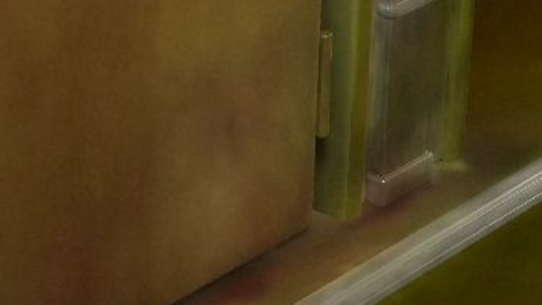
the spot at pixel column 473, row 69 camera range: 58.2 cm
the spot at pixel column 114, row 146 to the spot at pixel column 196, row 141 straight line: 2.5 cm
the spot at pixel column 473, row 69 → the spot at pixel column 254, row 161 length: 11.8 cm
